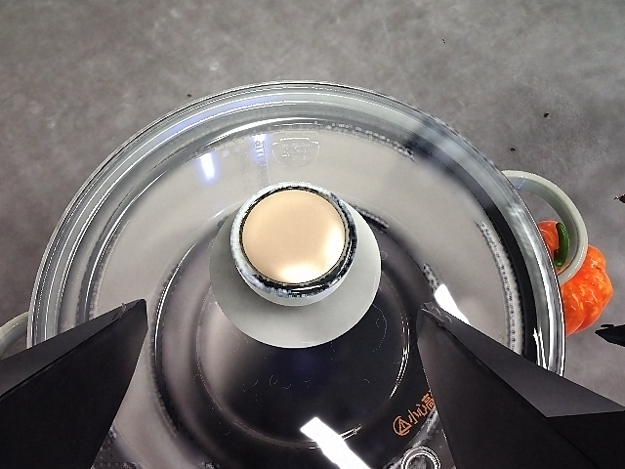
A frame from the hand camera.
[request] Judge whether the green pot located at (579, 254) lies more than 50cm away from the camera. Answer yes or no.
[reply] no
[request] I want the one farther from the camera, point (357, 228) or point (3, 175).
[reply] point (3, 175)
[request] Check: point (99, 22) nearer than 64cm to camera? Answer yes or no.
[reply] yes
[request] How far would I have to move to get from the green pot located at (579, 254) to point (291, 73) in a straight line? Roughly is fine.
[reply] roughly 30cm
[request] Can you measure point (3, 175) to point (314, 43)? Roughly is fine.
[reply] roughly 30cm
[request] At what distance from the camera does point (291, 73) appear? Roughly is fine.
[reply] roughly 45cm
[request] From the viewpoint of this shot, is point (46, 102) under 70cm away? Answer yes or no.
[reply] yes
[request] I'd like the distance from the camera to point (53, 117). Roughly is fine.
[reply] roughly 42cm
